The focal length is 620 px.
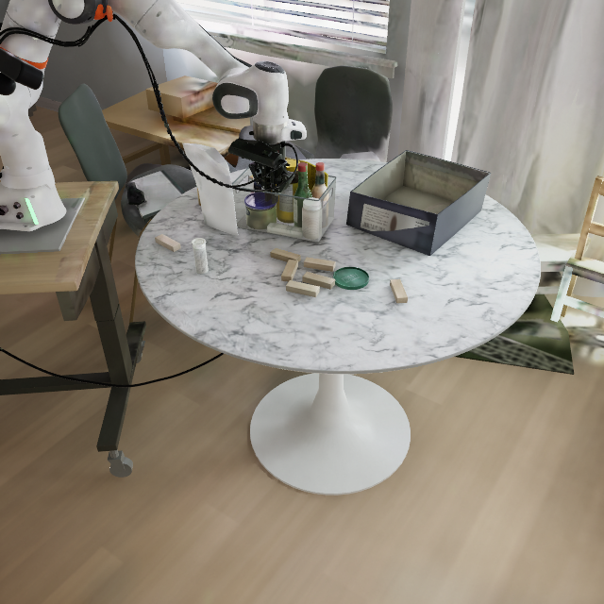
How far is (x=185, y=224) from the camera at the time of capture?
1.742 m

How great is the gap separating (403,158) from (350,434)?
2.902 feet

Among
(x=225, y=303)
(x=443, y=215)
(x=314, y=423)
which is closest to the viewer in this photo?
(x=225, y=303)

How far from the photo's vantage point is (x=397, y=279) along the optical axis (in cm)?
148.3

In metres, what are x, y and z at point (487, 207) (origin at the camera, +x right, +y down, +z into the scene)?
(0.537, -0.275, 1.810)

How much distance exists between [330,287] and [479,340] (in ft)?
1.190

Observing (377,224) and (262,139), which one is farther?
(377,224)

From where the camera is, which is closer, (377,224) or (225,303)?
(225,303)

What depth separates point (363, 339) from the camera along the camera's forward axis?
133.1 centimetres

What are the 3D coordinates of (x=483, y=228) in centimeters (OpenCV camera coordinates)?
(49.7, -20.0, 170.8)

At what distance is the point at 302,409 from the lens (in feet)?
6.936

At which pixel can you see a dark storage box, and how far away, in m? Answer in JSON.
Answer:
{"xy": [391, 198], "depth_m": 1.852}

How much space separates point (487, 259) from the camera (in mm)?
1584

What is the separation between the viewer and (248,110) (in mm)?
1474

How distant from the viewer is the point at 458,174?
5.849 ft

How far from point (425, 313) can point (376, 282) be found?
159 millimetres

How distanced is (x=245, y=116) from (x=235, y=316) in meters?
0.484

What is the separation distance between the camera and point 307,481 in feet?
6.316
